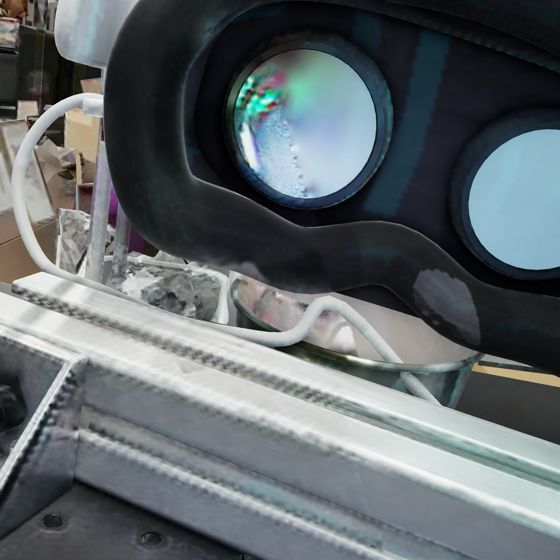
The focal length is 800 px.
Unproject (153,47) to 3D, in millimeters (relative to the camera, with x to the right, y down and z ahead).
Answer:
(-29, -54, 184)

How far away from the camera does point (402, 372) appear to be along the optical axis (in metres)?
0.239

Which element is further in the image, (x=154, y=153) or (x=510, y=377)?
(x=510, y=377)

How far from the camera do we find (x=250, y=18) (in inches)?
9.85

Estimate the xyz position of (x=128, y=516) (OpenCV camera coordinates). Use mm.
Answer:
(-40, 62, 209)

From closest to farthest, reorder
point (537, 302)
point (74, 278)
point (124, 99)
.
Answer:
point (124, 99) → point (537, 302) → point (74, 278)

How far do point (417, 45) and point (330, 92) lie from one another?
0.032m

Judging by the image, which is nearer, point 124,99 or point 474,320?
point 124,99

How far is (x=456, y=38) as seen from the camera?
245 mm

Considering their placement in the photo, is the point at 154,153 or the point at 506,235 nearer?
the point at 154,153

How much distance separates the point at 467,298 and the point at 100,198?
123.8 cm

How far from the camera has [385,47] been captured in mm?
248

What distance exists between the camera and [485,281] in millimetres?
271

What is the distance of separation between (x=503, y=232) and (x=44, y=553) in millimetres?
163

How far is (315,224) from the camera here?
27.1 centimetres

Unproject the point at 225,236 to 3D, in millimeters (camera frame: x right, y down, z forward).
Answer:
(-15, -12, 220)

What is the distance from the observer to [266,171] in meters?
0.255

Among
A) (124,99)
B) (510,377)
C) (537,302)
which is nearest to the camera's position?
(124,99)

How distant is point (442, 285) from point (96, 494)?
4.66 inches

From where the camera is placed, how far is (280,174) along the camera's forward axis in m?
0.254

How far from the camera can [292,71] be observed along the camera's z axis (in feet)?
0.796

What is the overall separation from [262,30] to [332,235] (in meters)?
0.068
